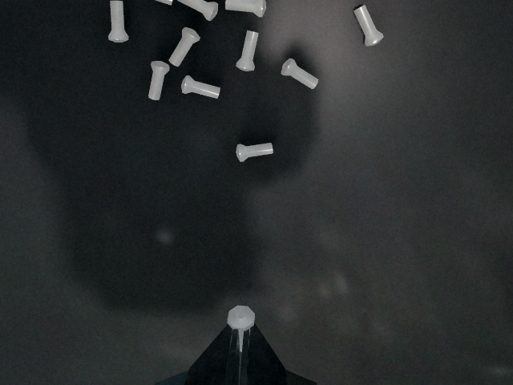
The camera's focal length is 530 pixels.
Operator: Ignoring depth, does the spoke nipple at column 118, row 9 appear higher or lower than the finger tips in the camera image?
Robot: higher
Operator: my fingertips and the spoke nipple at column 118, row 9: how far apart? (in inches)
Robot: 4.1 inches
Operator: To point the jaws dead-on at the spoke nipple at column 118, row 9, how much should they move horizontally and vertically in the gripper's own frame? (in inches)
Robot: 1.5 inches to the left; 3.0 inches up
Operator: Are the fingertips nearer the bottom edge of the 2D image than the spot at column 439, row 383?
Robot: no
